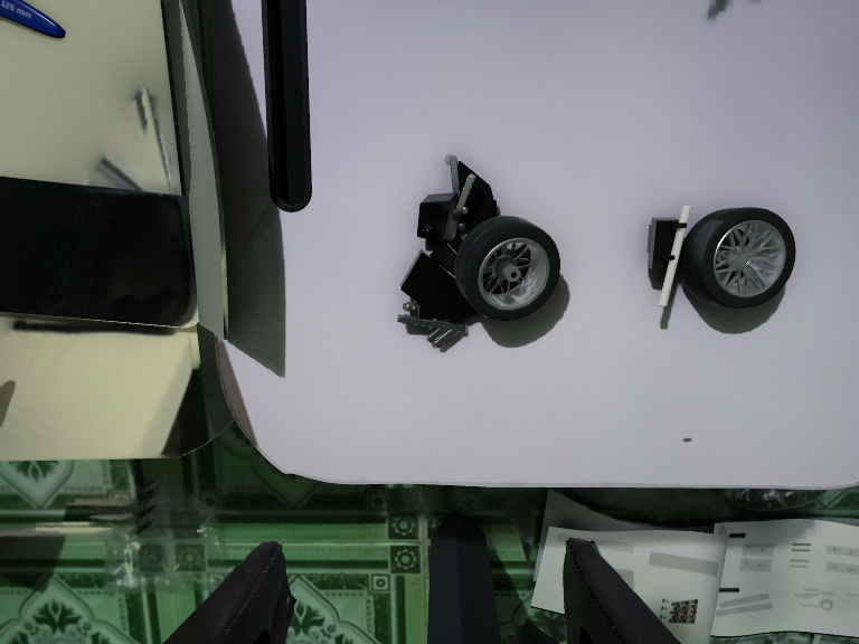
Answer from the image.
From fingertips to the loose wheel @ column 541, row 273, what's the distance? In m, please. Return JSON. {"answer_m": 0.166}
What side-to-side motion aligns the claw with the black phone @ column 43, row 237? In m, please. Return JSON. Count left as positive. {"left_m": 0.224}
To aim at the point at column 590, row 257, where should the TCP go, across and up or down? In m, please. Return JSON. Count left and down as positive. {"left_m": -0.085, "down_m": -0.006}
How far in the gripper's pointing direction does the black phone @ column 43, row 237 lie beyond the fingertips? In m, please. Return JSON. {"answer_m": 0.206}
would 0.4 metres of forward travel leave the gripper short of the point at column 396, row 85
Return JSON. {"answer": false}
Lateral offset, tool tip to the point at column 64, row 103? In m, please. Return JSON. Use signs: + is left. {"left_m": 0.208}
